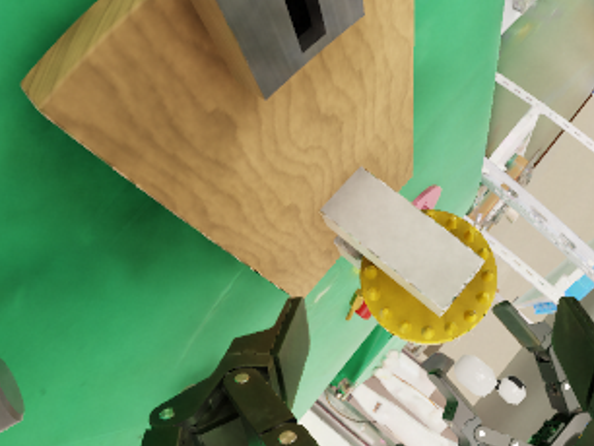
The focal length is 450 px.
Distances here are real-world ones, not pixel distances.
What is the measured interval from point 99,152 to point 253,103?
1.63 inches

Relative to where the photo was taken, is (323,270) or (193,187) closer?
(193,187)

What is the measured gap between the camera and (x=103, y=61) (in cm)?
7.1

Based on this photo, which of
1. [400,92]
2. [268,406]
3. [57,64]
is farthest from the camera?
[400,92]

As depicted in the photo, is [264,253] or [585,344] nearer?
[585,344]

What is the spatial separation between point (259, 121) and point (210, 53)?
0.03 meters

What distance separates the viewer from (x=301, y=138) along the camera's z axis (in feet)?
0.45

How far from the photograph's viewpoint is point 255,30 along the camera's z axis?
0.08m

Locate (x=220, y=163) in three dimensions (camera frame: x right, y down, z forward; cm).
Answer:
(-2.0, -1.6, 11.5)

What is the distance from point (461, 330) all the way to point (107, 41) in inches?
6.59

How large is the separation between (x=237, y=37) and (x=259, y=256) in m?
0.10

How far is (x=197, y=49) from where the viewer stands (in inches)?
3.35

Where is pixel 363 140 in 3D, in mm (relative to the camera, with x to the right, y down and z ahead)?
(25, -32, 170)

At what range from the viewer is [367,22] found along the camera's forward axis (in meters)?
0.12

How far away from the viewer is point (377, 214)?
175 mm

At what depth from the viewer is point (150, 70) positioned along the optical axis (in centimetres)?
8.0

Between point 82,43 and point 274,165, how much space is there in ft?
0.25

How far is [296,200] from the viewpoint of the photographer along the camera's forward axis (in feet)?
0.53

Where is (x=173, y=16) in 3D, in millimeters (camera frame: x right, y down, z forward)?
(-24, -38, 76)

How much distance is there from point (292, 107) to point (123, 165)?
0.169 ft

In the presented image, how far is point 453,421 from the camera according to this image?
23.6 centimetres

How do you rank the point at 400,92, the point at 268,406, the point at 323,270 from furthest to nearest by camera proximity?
the point at 323,270 → the point at 400,92 → the point at 268,406

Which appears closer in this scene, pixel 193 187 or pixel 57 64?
pixel 57 64
